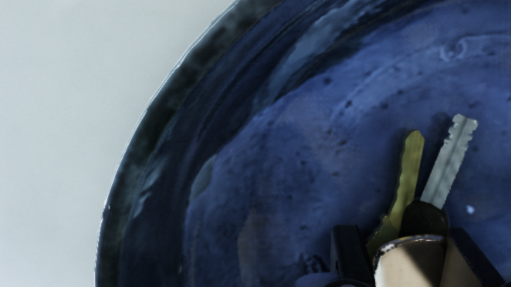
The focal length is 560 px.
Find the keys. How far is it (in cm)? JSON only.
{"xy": [404, 286], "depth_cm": 16.2}
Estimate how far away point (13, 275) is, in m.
0.202
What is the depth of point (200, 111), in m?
0.113
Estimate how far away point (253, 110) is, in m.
0.140
